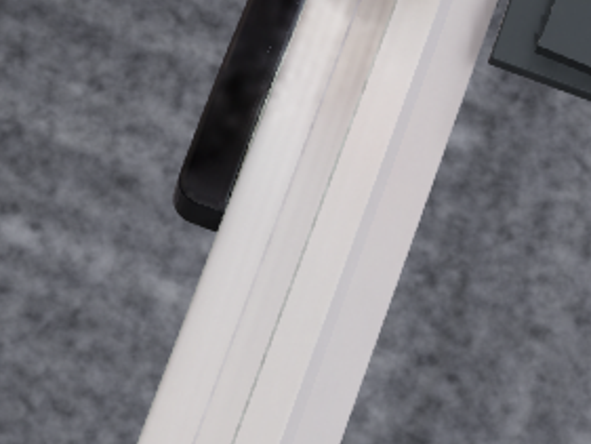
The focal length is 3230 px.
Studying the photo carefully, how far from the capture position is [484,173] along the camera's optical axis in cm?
119.4

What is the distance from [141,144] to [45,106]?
3.8cm

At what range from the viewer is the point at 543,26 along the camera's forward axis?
0.502m

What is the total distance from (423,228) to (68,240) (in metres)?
0.130

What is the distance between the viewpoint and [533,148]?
1200 millimetres

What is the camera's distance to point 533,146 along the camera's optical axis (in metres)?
1.200

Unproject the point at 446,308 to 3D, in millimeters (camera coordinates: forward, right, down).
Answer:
(1174, 55, 31)

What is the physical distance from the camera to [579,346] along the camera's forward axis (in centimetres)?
117.6

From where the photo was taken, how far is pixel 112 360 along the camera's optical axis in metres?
1.151

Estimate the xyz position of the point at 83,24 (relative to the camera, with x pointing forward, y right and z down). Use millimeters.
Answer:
(1193, -78, -73)

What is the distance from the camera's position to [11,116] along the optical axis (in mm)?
1177

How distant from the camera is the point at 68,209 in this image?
1.168 meters

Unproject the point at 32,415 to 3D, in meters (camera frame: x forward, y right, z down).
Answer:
(1.141, -0.093, 0.068)

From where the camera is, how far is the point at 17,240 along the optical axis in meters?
1.162

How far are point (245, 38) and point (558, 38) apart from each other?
0.048 m
